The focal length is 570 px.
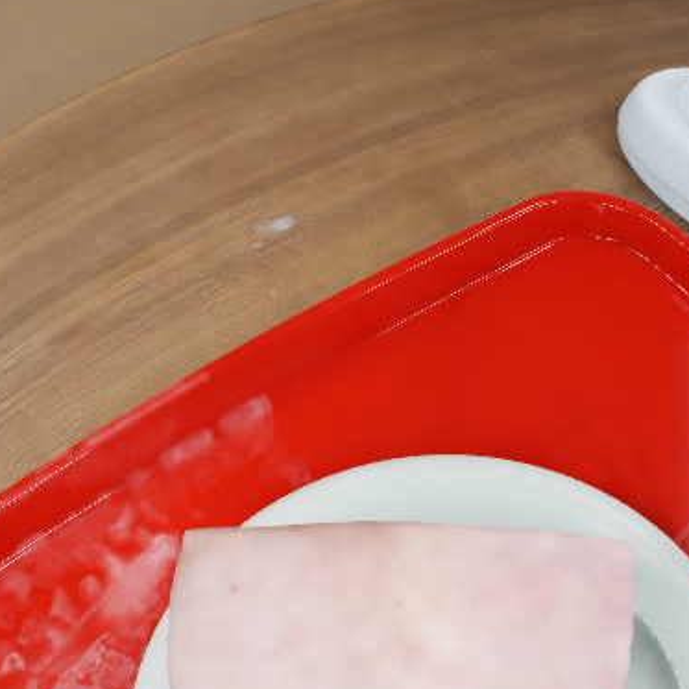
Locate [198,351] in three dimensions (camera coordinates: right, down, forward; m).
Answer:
(-0.058, 0.002, 0.221)

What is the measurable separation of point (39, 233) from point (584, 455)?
0.292m

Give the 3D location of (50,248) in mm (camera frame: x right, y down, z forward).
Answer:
(-157, -53, 277)

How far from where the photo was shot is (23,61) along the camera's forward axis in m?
0.354

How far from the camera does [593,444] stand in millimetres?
174

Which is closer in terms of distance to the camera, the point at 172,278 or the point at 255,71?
the point at 172,278

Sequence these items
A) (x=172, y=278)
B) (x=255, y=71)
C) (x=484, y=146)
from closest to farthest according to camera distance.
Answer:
(x=172, y=278), (x=484, y=146), (x=255, y=71)

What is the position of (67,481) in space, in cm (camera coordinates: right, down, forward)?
(-9.6, 4.4, 17.7)

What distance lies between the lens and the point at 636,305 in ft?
0.678

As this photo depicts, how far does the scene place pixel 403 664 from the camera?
2.11 inches

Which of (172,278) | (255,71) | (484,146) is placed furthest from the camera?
(255,71)

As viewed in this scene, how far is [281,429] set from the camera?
0.630 ft

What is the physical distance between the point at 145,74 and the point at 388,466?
1.254 feet

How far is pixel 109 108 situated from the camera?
369 mm

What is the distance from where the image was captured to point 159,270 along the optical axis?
9.96 inches

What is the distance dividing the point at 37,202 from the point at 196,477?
226 mm

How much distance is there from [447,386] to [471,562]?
138 mm

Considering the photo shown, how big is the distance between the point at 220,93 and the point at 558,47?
241 mm

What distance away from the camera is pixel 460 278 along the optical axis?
0.716 ft

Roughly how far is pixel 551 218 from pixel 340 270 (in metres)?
0.092

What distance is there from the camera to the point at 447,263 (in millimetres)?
214

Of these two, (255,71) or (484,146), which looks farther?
(255,71)
